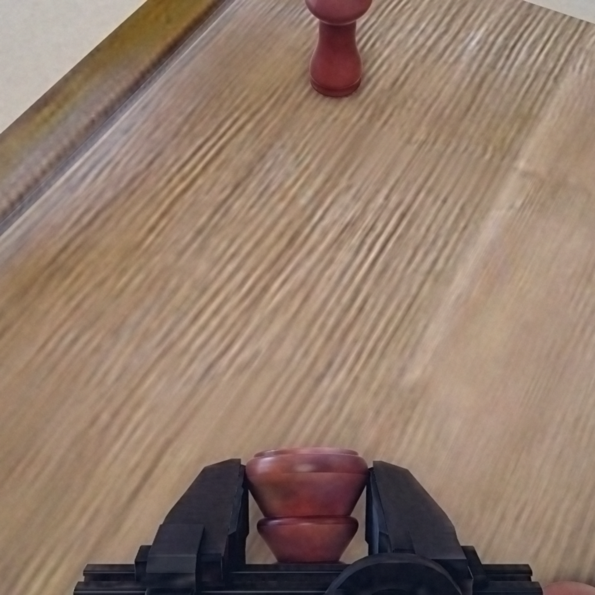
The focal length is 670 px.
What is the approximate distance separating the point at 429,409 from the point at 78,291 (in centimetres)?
14.4

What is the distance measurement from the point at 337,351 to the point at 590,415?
9.2 cm

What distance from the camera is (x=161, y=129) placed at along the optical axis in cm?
31.0

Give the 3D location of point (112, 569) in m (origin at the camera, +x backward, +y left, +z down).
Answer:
(-0.150, 0.042, 0.061)

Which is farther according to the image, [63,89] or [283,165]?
[63,89]

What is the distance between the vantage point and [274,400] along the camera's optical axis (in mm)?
241

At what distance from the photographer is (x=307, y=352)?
9.86 inches

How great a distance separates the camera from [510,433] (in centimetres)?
23.3

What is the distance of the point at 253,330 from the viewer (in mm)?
256

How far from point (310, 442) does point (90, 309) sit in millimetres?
101

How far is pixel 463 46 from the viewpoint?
1.097 feet

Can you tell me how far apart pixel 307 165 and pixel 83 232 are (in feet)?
0.330

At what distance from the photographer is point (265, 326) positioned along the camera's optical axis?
25.6 centimetres

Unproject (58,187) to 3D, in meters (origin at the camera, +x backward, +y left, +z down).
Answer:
(-0.293, 0.105, -0.048)

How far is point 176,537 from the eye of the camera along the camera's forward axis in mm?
146

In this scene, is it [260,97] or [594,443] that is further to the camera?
[260,97]

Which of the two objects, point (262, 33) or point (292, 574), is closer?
point (292, 574)
